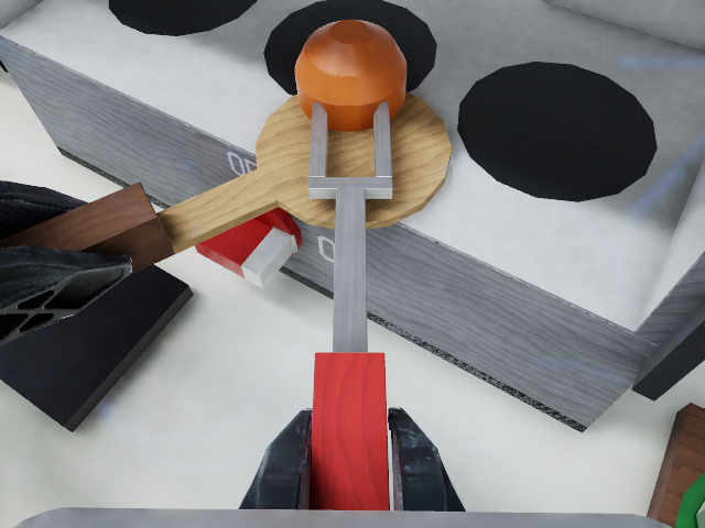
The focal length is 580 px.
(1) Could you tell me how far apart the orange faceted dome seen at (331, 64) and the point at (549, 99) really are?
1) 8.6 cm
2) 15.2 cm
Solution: 1
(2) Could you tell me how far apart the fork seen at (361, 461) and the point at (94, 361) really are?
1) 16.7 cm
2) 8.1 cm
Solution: 1
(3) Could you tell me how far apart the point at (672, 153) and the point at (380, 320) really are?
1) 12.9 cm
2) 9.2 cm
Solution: 1
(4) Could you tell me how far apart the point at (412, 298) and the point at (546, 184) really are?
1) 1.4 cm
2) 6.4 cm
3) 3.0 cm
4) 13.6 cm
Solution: 2
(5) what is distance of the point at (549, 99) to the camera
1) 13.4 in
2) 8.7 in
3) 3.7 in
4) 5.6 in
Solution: 2
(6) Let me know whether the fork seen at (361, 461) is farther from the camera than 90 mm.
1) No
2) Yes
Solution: 2
